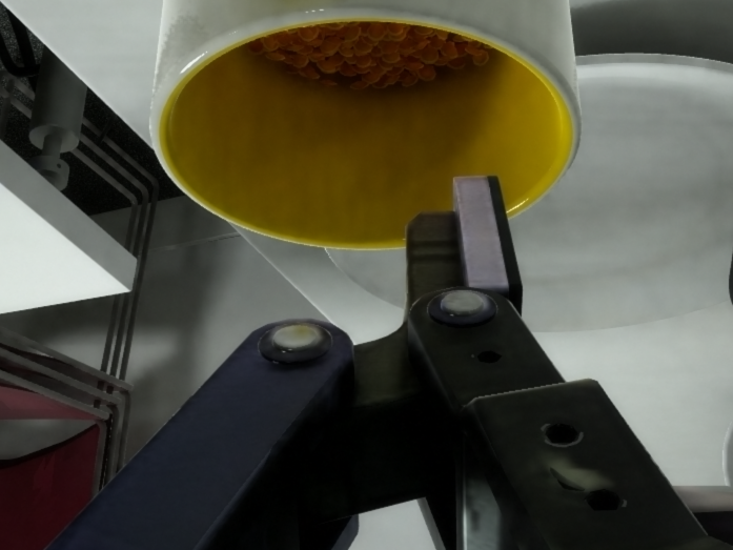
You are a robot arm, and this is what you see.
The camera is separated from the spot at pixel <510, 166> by 23.6 cm.
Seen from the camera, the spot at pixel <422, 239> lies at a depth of 15.0 cm.
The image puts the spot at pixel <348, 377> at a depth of 11.6 cm.
